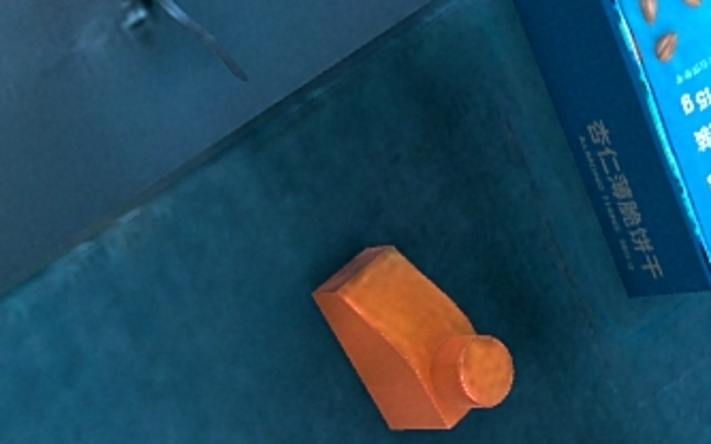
The distance from the camera to the orange block seen at (398,344) is 742 mm.
The real-world distance between the surface at (368,400) and the orange block seen at (398,344) is approximately 39 mm.
Measured point to point, the surface at (90,376) and the surface at (575,280) are 227 mm apart.
